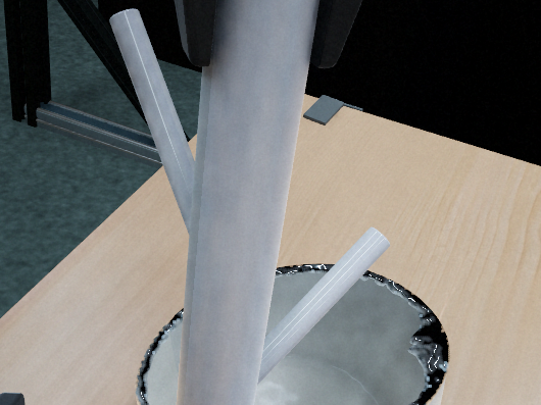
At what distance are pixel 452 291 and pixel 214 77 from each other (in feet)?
1.299

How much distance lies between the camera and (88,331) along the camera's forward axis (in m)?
0.462

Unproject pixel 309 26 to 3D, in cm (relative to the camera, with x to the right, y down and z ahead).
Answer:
(0.7, -3.2, 15.5)

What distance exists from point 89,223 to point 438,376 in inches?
49.28

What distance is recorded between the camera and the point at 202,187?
0.573 feet

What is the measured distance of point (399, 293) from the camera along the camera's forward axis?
15.28 inches

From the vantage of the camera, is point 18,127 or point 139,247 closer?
point 139,247

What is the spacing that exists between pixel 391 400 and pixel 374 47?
58.90 inches

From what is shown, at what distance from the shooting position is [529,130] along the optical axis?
5.866ft

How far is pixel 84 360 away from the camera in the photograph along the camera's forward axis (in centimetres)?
44.4

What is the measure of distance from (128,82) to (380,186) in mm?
1092

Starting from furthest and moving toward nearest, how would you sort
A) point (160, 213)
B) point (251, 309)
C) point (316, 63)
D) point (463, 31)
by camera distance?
point (463, 31), point (160, 213), point (251, 309), point (316, 63)

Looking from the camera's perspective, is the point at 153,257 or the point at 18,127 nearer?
the point at 153,257

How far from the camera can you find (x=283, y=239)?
550 mm

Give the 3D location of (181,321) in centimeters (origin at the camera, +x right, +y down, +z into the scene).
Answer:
(-4.1, 5.5, 39.5)

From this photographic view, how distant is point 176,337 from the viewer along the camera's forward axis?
39.4 cm

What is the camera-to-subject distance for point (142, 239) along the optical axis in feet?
1.747

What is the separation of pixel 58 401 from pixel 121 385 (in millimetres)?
33

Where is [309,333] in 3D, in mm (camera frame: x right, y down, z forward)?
(20, 66, 432)

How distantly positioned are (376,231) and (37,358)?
271 mm

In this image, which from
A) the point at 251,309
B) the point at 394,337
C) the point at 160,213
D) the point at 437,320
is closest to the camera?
the point at 251,309

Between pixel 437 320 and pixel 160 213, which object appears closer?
pixel 437 320

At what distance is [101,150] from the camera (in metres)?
1.727
